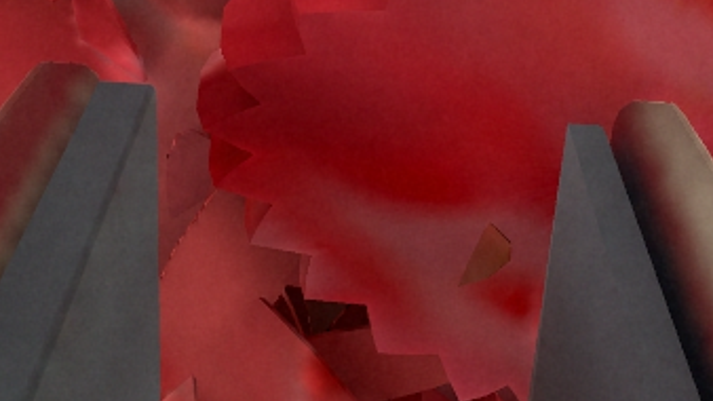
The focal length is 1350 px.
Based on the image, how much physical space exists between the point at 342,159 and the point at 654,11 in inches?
0.91

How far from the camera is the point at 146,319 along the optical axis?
76mm

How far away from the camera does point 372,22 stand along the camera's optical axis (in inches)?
3.30

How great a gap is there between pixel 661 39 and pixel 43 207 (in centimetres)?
4.7

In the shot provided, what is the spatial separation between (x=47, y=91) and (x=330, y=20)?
19mm

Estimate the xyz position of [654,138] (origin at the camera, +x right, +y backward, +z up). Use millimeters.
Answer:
(16, -71, 3)

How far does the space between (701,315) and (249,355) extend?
0.188 ft

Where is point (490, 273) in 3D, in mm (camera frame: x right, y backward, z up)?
(10, -96, -5)

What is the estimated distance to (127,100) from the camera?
2.85 inches

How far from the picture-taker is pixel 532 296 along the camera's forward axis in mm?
99

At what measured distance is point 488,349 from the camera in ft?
0.325

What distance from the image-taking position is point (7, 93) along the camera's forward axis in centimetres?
10.3

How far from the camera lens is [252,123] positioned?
8.7 cm

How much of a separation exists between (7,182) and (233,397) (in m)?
0.055

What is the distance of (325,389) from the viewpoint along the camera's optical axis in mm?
104

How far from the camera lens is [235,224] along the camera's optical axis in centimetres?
10.1

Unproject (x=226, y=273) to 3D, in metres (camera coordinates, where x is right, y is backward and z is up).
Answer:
(-0.010, -0.104, -0.006)

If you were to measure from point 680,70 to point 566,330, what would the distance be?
0.095 feet
